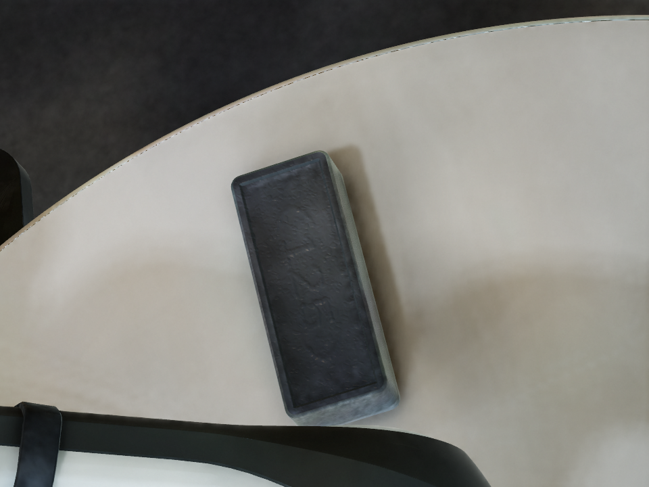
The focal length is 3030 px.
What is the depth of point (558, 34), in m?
1.47
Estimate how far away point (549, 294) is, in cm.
143.0
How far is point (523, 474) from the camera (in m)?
1.40
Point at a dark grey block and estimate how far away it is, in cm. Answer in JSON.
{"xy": [317, 360], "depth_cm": 141.7}
